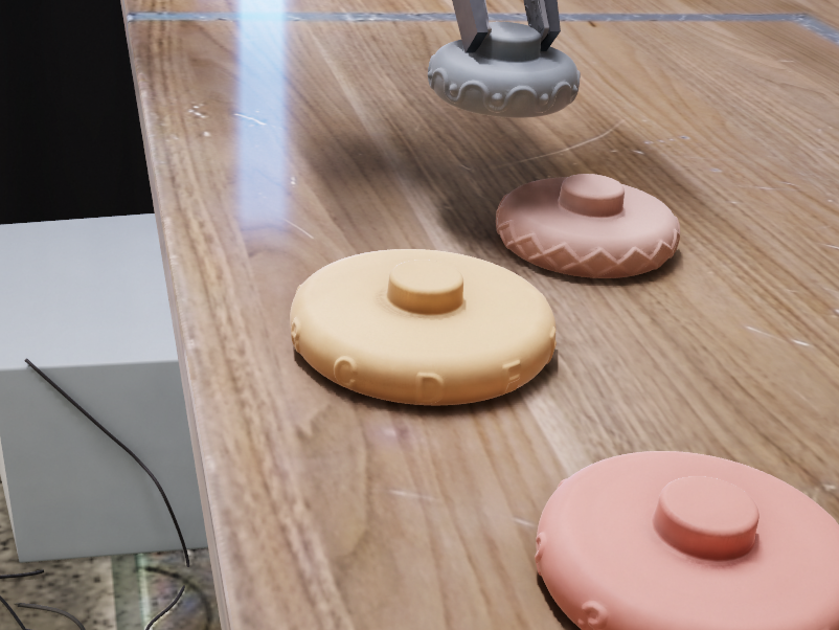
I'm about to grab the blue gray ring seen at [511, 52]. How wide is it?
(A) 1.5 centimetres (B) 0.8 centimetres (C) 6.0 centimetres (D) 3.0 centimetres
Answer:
C
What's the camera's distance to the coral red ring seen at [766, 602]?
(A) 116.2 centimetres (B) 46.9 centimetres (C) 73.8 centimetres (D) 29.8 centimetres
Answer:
D
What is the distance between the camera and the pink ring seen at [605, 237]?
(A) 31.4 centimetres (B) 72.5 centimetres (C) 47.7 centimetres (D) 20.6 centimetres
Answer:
C
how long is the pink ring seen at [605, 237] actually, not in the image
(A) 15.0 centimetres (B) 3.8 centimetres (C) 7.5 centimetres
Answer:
C
